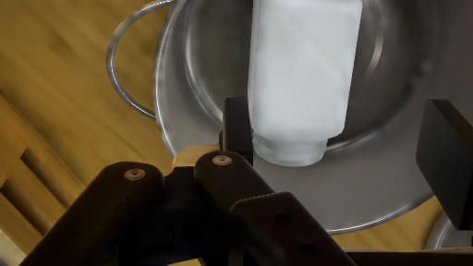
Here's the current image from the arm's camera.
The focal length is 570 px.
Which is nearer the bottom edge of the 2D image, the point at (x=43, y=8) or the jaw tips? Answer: The jaw tips are nearer the bottom of the 2D image than the point at (x=43, y=8).
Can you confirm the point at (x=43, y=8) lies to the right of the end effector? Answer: no
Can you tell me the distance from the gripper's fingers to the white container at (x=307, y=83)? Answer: approx 39 millimetres
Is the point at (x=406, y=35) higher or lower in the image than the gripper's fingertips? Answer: The point at (x=406, y=35) is higher in the image.
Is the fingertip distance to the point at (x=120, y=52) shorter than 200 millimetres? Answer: yes
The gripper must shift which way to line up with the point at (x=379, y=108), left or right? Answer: Right, as far as I can tell.
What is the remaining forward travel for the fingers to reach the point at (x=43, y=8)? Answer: About 78 millimetres along the axis.
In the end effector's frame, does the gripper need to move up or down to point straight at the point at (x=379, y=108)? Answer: It's down in the gripper's frame.
